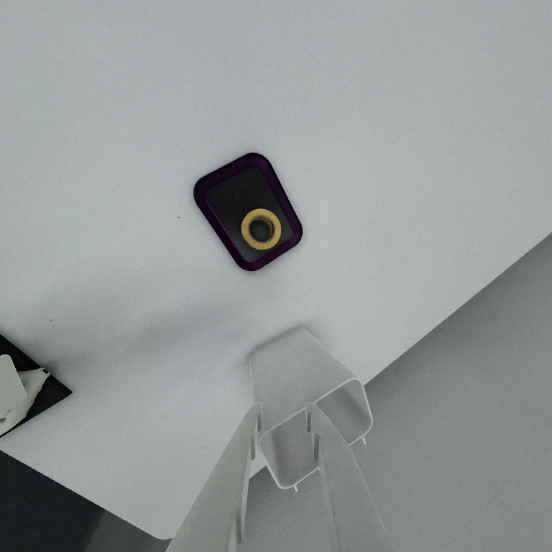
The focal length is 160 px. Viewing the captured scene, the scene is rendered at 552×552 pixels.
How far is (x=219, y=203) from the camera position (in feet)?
0.564

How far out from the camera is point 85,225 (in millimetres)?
149

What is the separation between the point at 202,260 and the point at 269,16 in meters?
0.252

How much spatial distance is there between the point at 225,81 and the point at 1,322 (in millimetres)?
304

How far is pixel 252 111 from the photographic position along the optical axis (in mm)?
170

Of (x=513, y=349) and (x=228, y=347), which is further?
(x=513, y=349)

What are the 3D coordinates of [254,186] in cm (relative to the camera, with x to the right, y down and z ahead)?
(-2.3, -9.9, 17.8)

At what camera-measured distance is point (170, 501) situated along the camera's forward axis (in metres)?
0.215

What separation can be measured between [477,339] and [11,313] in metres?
0.648

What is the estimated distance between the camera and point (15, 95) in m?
0.126

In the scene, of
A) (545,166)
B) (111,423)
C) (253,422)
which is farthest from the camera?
(545,166)

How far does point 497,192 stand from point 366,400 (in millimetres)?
434

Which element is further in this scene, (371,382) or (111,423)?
(371,382)

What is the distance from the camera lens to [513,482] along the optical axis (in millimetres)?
181

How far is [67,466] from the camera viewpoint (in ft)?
0.577

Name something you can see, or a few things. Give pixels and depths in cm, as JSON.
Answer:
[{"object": "yellow tape", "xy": [276, 235], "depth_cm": 17.5}]

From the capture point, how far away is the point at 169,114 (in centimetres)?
15.2

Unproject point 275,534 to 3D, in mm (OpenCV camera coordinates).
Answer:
(-1, 368, 231)
